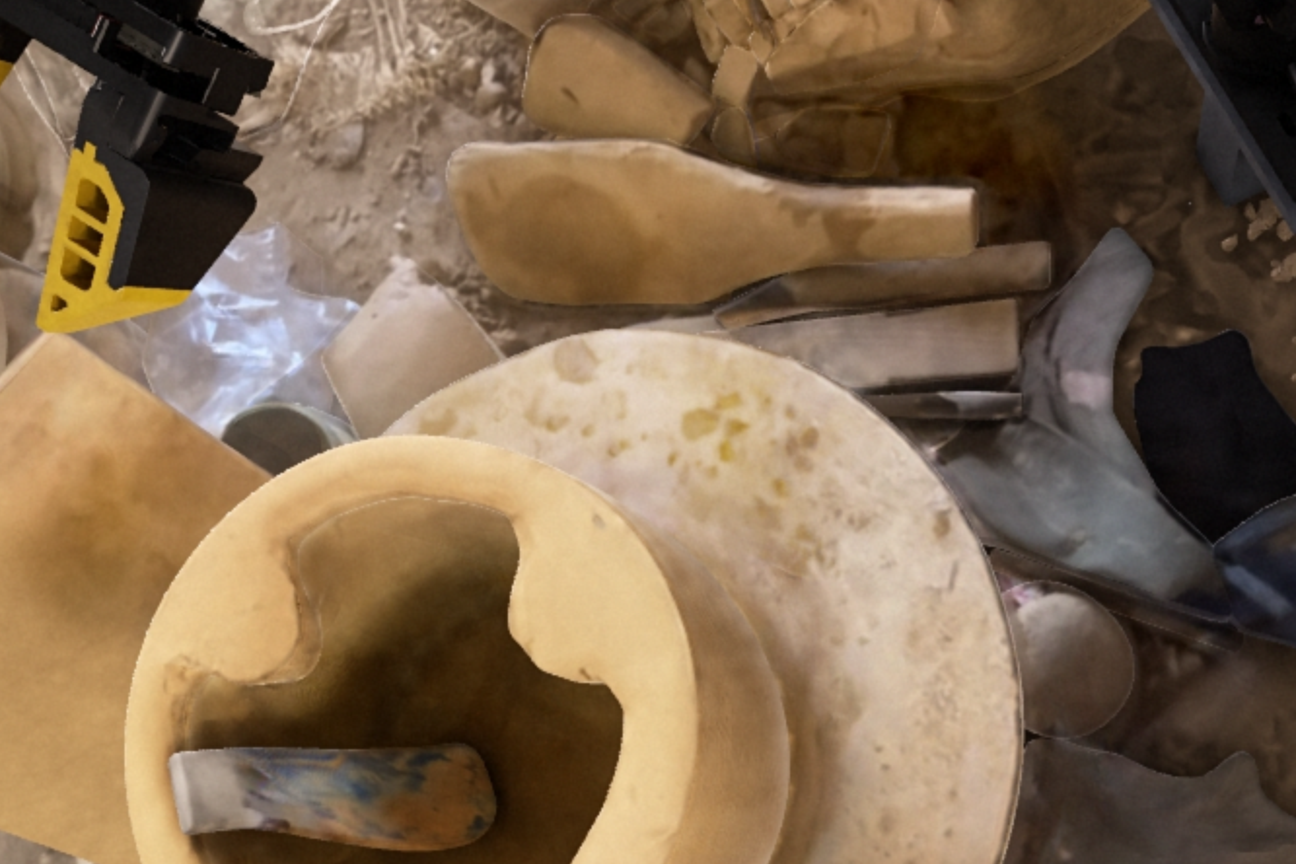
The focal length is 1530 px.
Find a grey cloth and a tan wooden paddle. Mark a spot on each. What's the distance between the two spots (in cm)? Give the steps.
Grey cloth: pixel (1040, 475), depth ≈ 95.6 cm
Tan wooden paddle: pixel (631, 224), depth ≈ 102.7 cm
Offset in the image plane ≈ 30.9 cm
Depth offset = 102.7 − 95.6 = 7.1 cm
Total distance = √(offset in the image plane² + depth offset²) = √(30.9² + 7.1²) = 31.7 cm
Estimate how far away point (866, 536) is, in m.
0.822
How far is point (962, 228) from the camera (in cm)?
93.9
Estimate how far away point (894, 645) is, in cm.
80.9
